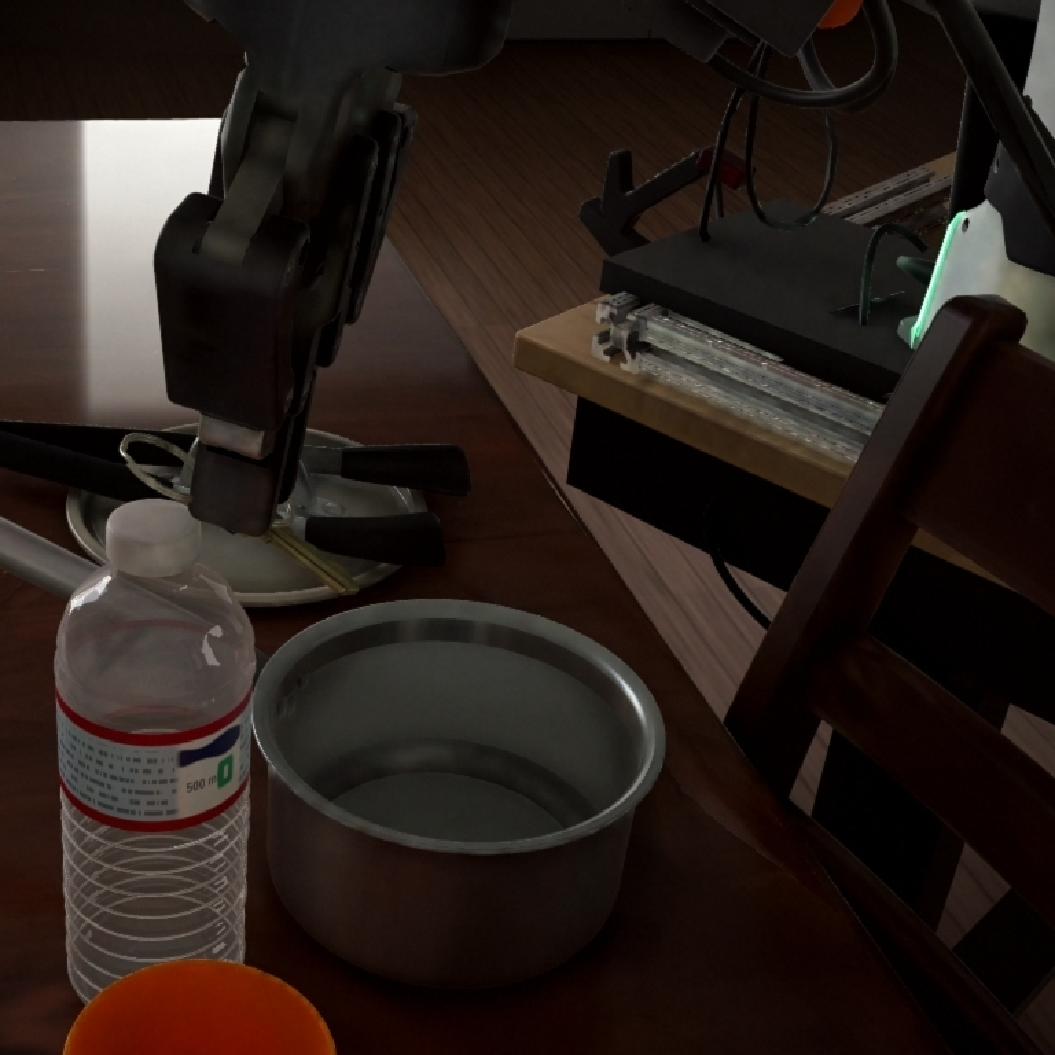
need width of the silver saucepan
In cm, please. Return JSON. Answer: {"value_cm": 13.7}
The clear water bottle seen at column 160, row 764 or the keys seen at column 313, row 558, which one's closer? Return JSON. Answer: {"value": "keys"}
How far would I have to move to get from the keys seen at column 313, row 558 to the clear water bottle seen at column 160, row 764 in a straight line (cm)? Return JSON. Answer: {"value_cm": 11.2}
